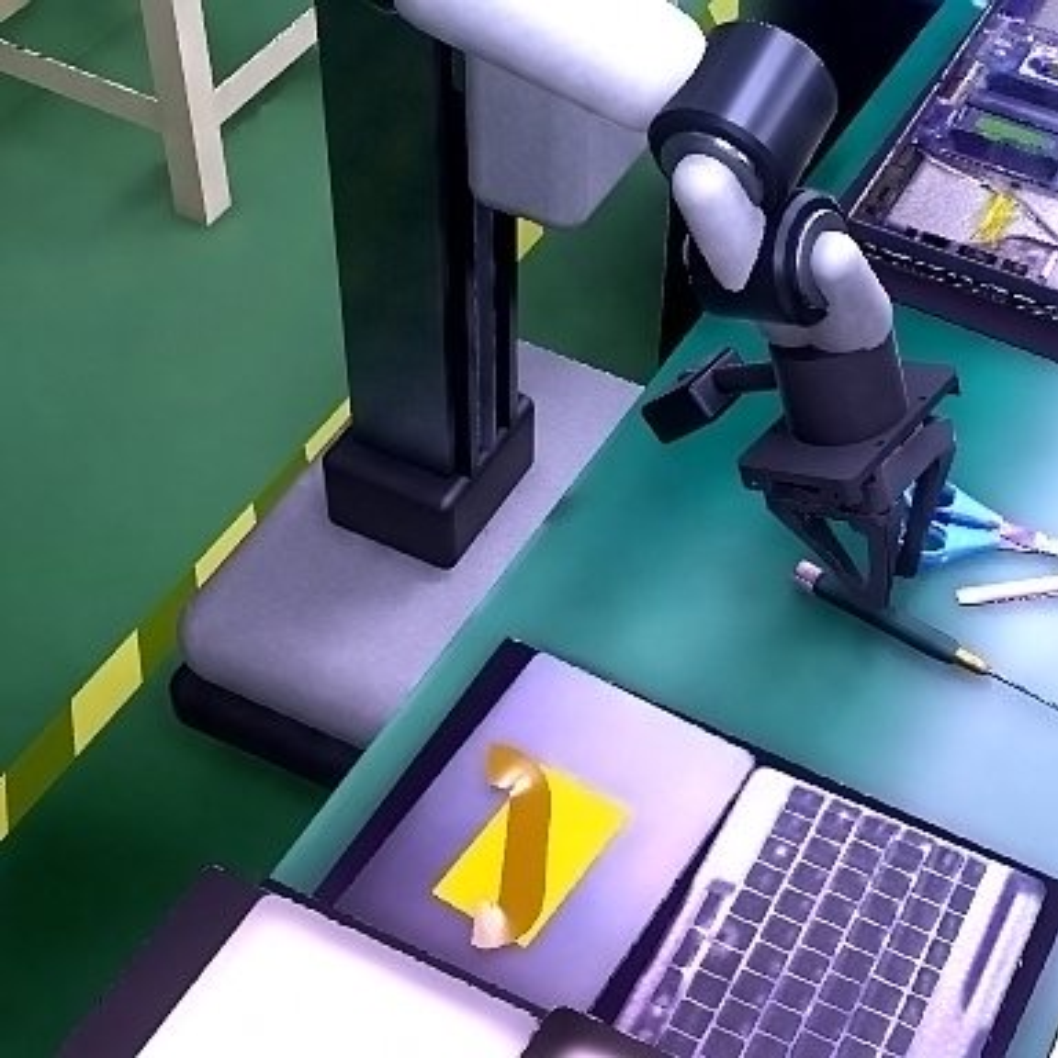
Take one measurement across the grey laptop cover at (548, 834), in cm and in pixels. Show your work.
True span ≈ 12.1 cm
Endpoints: (446, 765), (660, 910)
Span in pixels = √((660 - 446)² + (910 - 765)²) = 258 px
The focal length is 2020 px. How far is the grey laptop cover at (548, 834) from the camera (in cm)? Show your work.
Distance = focal length · true span / span in pixels = 2020 · 12.1 / 258 = 94.7 cm
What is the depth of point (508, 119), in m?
1.362
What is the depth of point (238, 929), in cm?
76.1
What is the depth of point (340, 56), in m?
1.440
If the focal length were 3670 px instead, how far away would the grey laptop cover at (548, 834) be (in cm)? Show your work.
Distance = focal length · true span / span in pixels = 3670 · 12.1 / 258 = 172.1 cm
